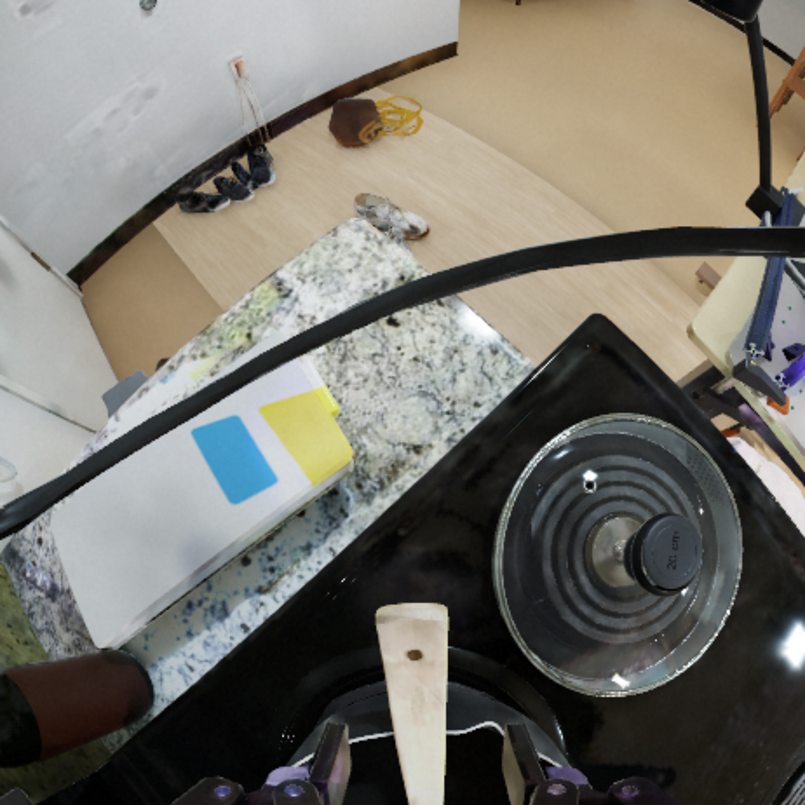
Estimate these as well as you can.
From the fingertips, the distance to the dark bottle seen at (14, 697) comes to two hundred ninety-one millimetres.
The straight-line distance between the gripper tips and the glass lid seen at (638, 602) is one hundred eighty-three millimetres.
The end effector points straight at the wooden slotted spatula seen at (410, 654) after shifting six millimetres to the left and twenty-five millimetres up.
